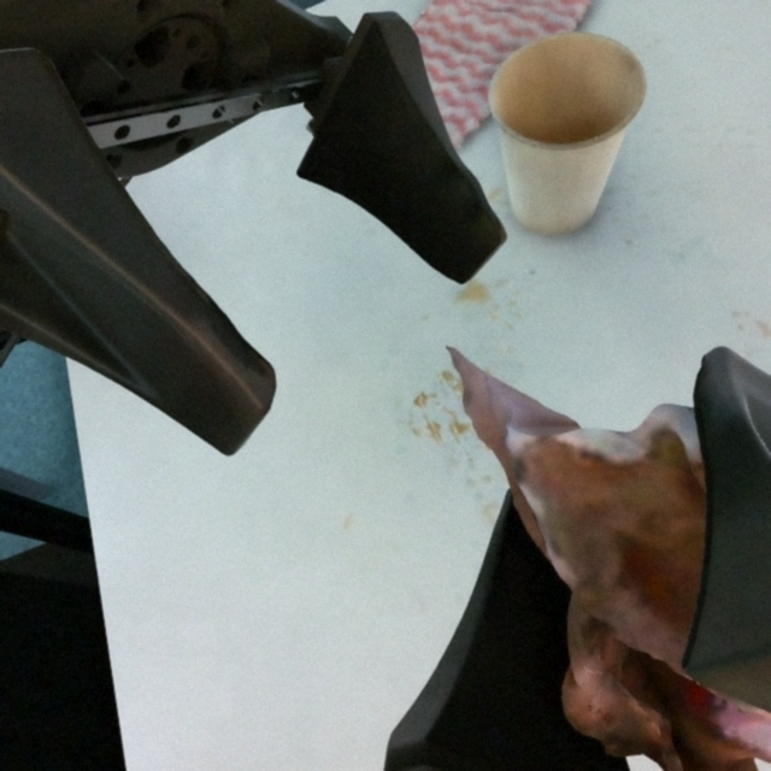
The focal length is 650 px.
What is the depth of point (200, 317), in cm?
11.1
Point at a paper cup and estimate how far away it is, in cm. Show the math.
Position in the image: (570, 151)
Edge pixels: (488, 97), (616, 155)
Apparent span = sqrt((616 - 488)^2 + (155 - 97)^2) = 141 px
True span: about 7.1 cm
Distance = focal length * true span / apparent span = 650 * 7.1 / 141 = 32.7 cm
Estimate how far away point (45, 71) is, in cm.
10.7
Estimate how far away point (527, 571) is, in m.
0.157
